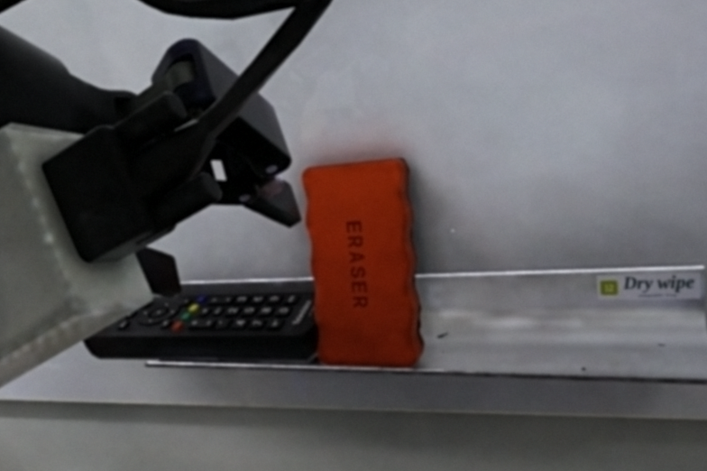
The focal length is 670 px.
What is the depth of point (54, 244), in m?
0.114
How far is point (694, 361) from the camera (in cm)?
31.7
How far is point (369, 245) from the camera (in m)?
0.353
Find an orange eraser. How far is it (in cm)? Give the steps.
Pixel: (360, 318)
Endpoints: (354, 162), (373, 366)
Apparent span = sqrt((373 - 354)^2 + (366 - 162)^2) = 205 px
Physical span: about 10.9 cm
Depth = focal length * physical span / apparent span = 670 * 10.9 / 205 = 35.6 cm
